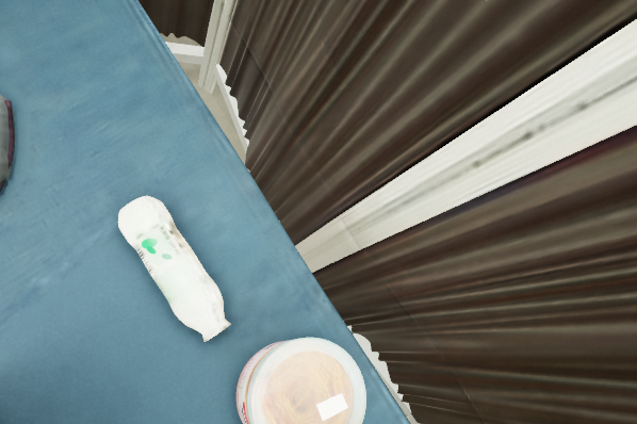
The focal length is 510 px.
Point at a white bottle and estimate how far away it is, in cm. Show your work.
Pixel: (198, 309)
Opposite edges: (131, 201), (217, 333)
Span in the image = sqrt((217 - 131)**2 + (333 - 201)**2) = 158 px
Real span ~ 11.5 cm
Distance = focal length * real span / span in the image = 510 * 11.5 / 158 = 37.1 cm
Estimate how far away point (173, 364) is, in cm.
38.4
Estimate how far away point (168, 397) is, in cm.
37.8
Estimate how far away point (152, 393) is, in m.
0.375
